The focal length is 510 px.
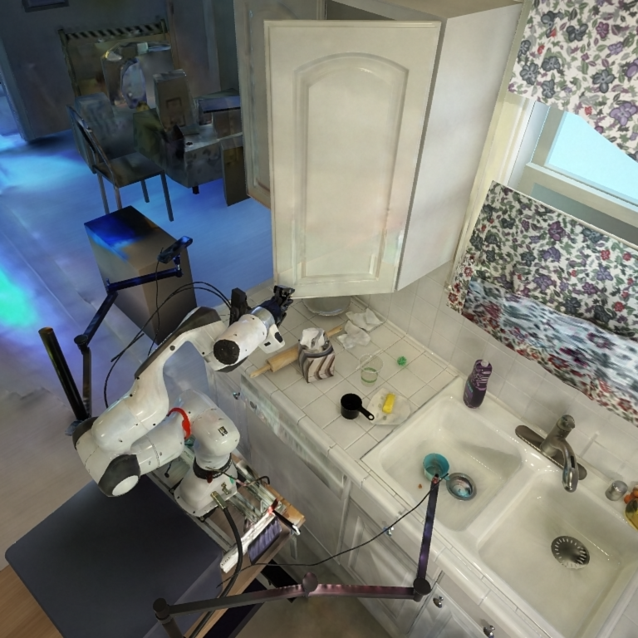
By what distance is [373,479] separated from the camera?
166.4 centimetres

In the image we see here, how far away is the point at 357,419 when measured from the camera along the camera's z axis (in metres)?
1.831

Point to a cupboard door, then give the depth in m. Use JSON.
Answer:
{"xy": [339, 240], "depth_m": 1.434}

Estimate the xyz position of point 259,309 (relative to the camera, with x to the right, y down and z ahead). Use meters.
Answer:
(-0.156, -0.025, 1.344)

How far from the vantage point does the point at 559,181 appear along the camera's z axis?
57.66 inches

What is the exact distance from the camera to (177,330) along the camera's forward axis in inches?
50.78

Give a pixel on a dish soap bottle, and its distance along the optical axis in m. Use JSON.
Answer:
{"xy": [483, 372], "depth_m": 1.749}

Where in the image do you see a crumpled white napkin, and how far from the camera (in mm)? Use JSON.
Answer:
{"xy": [354, 331], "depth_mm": 2133}

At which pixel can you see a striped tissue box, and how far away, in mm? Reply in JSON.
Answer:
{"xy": [321, 365], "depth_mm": 1896}

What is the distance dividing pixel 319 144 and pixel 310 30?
0.820 ft

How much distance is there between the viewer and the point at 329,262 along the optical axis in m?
1.482

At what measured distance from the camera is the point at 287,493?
7.639ft

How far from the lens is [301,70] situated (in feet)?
3.652

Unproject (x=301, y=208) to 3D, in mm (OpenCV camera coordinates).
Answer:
(-45, -294, 1350)

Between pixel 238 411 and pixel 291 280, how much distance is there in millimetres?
1031

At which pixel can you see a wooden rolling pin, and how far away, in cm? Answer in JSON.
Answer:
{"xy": [274, 364], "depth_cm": 193.9}

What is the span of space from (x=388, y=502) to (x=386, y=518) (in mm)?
111

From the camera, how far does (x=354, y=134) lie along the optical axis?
4.020 ft

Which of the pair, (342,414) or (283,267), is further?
(342,414)

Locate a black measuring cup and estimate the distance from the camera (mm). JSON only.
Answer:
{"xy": [350, 405], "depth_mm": 1872}

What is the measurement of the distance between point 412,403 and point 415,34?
1232mm

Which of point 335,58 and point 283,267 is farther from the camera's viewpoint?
point 283,267

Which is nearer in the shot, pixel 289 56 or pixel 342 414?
pixel 289 56
